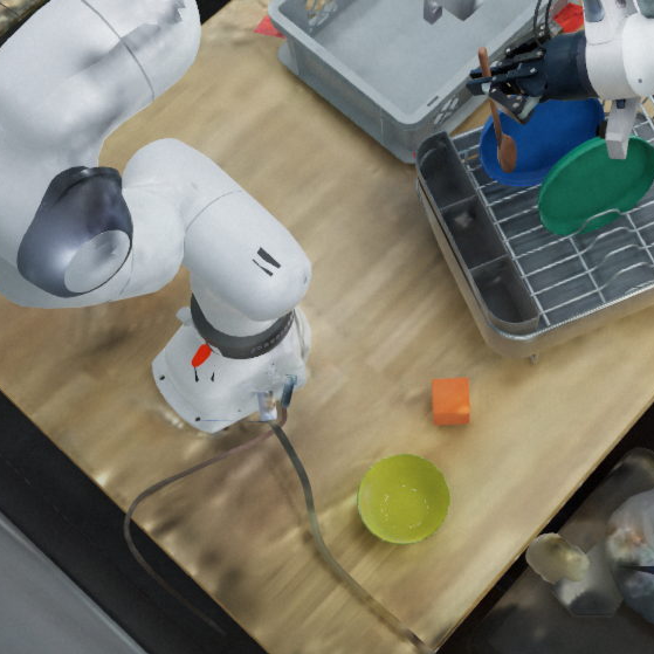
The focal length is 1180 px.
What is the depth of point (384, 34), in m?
1.839
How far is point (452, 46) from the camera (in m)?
1.836
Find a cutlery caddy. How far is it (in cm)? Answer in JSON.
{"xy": [489, 284], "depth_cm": 161.0}
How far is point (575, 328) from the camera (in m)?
1.580
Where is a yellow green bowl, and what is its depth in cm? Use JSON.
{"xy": [390, 500], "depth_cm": 158.4}
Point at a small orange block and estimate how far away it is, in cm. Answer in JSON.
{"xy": [455, 394], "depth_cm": 158.5}
